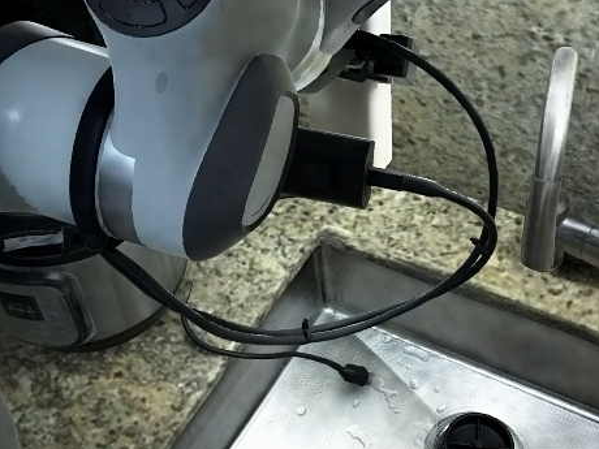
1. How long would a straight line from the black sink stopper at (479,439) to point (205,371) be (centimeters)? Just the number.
33.5
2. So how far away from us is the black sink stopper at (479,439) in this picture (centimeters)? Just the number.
120.9
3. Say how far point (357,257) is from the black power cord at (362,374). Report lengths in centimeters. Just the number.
14.6
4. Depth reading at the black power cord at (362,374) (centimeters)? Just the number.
127.4
